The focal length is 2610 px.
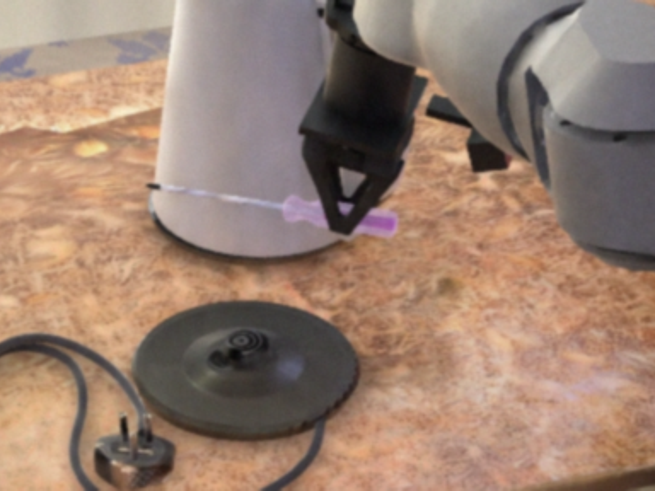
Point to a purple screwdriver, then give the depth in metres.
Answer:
(314, 215), 1.787 metres

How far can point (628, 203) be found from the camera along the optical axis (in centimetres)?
123.4

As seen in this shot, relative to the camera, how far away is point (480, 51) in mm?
1387

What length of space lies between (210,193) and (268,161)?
0.282 ft

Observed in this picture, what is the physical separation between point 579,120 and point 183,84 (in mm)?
683

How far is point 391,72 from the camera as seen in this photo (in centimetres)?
169.3

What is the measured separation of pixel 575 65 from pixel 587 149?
0.06m

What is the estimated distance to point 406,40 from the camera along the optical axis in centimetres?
152.1

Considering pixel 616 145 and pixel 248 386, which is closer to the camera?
pixel 616 145

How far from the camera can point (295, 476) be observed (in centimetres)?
170.6

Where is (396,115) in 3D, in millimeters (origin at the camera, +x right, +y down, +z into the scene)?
(46, -86, 1719)

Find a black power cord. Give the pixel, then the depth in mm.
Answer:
(156,454), 1708 mm

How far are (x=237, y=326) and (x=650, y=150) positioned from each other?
0.67 metres

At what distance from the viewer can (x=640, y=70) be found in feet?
4.04

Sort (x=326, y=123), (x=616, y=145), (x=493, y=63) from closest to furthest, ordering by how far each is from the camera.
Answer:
(x=616, y=145) → (x=493, y=63) → (x=326, y=123)

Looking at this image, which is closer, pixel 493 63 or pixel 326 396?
pixel 493 63

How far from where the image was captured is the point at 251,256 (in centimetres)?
191.4

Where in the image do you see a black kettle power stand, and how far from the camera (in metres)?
[273, 362], 1.793 metres

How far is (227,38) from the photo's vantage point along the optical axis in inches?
72.63

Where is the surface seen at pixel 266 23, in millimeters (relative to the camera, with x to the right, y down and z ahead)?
(-43, -157, 1836)
